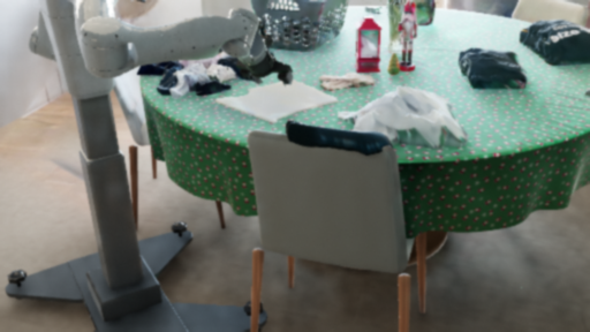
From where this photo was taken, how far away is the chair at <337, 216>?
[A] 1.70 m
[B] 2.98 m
[A] 1.70 m
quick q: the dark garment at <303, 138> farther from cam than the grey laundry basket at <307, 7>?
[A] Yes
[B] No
[B] No
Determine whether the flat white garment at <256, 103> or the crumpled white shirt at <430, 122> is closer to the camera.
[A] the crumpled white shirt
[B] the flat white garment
[A] the crumpled white shirt
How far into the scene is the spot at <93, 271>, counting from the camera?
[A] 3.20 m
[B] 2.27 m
[B] 2.27 m
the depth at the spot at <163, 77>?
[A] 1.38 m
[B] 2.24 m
[B] 2.24 m
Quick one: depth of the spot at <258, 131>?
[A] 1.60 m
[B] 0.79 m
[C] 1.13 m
[A] 1.60 m
